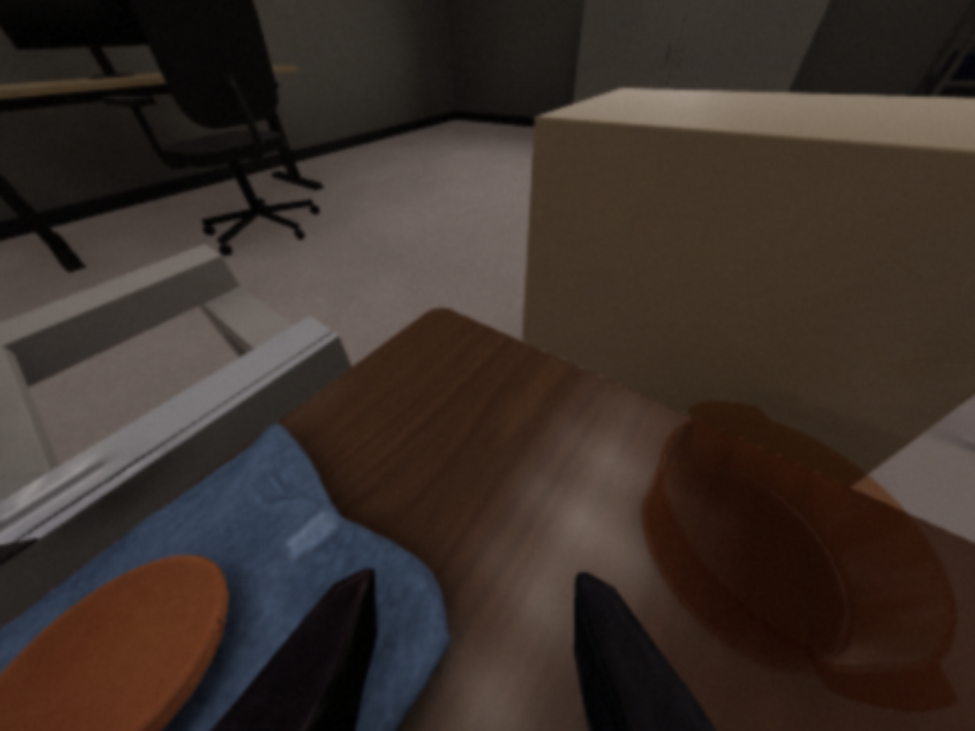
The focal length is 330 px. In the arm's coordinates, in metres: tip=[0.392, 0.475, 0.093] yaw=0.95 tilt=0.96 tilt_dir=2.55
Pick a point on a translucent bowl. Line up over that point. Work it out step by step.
Translucent bowl: at (723, 511)
Where the gripper would land: (481, 636)
Error right in the image ≈ 0.114 m
Error up in the image ≈ 0.043 m
Image right, in the arm's axes = (cos(yaw), sin(yaw)) = (cos(0.95), sin(0.95)) = (0.582, 0.813)
Image up, in the arm's axes = (-sin(yaw), cos(yaw)) = (-0.813, 0.582)
Move = error right * image right + error up * image up = 0.114 * (0.582, 0.813) + 0.043 * (-0.813, 0.582) = (0.031, 0.118) m
Target = tip + move = (0.392, 0.475) + (0.031, 0.118) = (0.423, 0.593) m
Length of the move = sqrt(0.031^2 + 0.118^2) = 0.122 m
Lined up to begin with (within 0.02 m)? 0.122 >= 0.02, so no
